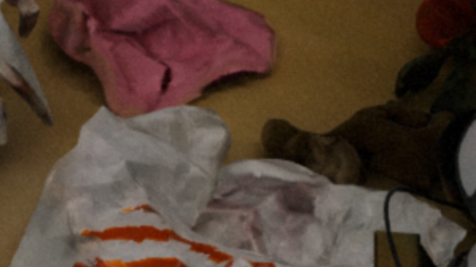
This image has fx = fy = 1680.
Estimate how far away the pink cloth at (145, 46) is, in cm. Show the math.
True size ~ 24.2 cm
Edges: (67, 53), (275, 36)
Apparent size = sqrt((275 - 67)**2 + (53 - 36)**2) = 209 px
Depth = focal length * true size / apparent size = 1680 * 24.2 / 209 = 194.5 cm
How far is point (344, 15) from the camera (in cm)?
196.4
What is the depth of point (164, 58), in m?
1.905
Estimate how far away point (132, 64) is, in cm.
187.3
